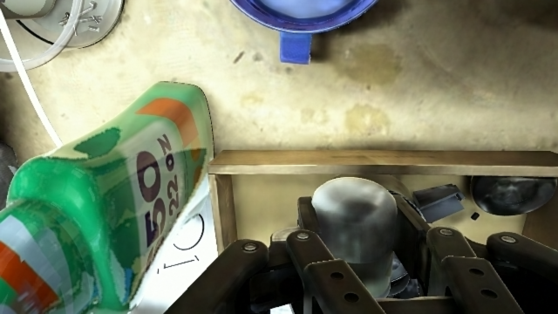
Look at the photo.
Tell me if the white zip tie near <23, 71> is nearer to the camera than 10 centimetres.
no
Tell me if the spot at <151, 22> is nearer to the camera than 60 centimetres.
yes
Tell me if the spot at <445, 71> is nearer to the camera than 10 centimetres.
no
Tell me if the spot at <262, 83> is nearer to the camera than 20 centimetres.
no
